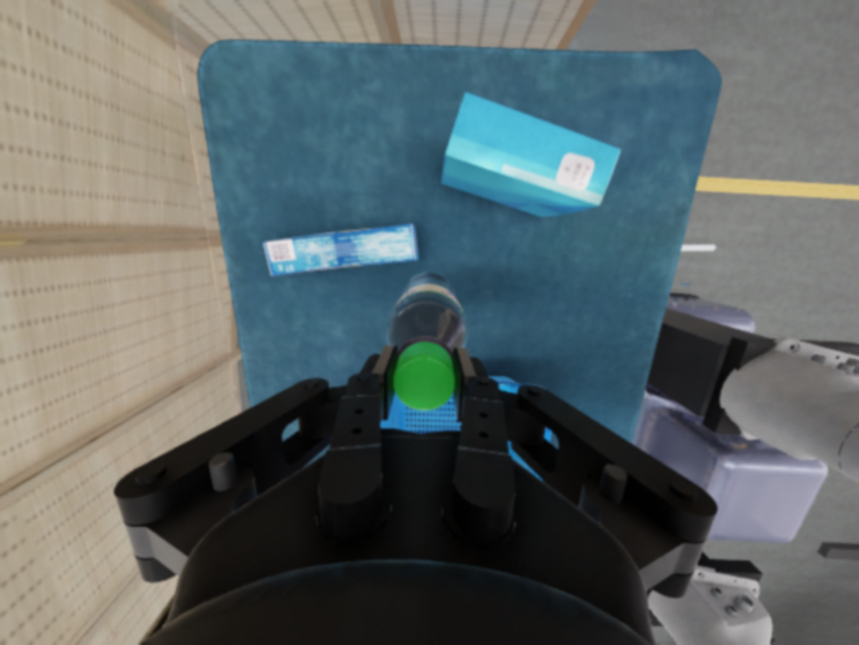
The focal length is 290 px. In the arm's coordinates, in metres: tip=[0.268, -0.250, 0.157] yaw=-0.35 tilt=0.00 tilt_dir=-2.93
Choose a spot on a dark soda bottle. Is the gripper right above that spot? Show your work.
Dark soda bottle: at (424, 304)
Going straight down, the gripper lands at: (426, 333)
Error right in the image ≈ -0.002 m
Error up in the image ≈ 0.024 m
Image right, in the arm's axes = (cos(yaw), sin(yaw)) = (cos(-0.35), sin(-0.35)) = (0.939, -0.343)
Image up, in the arm's axes = (-sin(yaw), cos(yaw)) = (0.343, 0.939)
Move = error right * image right + error up * image up = -0.002 * (0.939, -0.343) + 0.024 * (0.343, 0.939) = (0.006, 0.023) m
Goal = tip + move = (0.268, -0.250) + (0.006, 0.023) = (0.274, -0.227) m
Length of the move = sqrt(0.006^2 + 0.023^2) = 0.024 m
Lined up (within 0.02 m)? 0.024 >= 0.02, so no
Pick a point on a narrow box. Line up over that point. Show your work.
Narrow box: at (403, 243)
Going straight down, the gripper lands at: (426, 333)
Error right in the image ≈ -0.038 m
Error up in the image ≈ 0.057 m
Image right, in the arm's axes = (cos(yaw), sin(yaw)) = (cos(-0.35), sin(-0.35)) = (0.939, -0.343)
Image up, in the arm's axes = (-sin(yaw), cos(yaw)) = (0.343, 0.939)
Move = error right * image right + error up * image up = -0.038 * (0.939, -0.343) + 0.057 * (0.343, 0.939) = (-0.016, 0.067) m
Goal = tip + move = (0.268, -0.250) + (-0.016, 0.067) = (0.252, -0.183) m
Length of the move = sqrt((-0.016)^2 + 0.067^2) = 0.069 m
Lined up already (within 0.02 m)? 0.069 >= 0.02, so no
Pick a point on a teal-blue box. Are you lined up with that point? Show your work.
Teal-blue box: at (482, 139)
Going straight down, the gripper lands at: (426, 333)
Error right in the image ≈ 0.045 m
Error up in the image ≈ 0.156 m
Image right, in the arm's axes = (cos(yaw), sin(yaw)) = (cos(-0.35), sin(-0.35)) = (0.939, -0.343)
Image up, in the arm's axes = (-sin(yaw), cos(yaw)) = (0.343, 0.939)
Move = error right * image right + error up * image up = 0.045 * (0.939, -0.343) + 0.156 * (0.343, 0.939) = (0.096, 0.131) m
Goal = tip + move = (0.268, -0.250) + (0.096, 0.131) = (0.364, -0.119) m
Length of the move = sqrt(0.096^2 + 0.131^2) = 0.162 m
Lined up (within 0.02 m)? 0.162 >= 0.02, so no
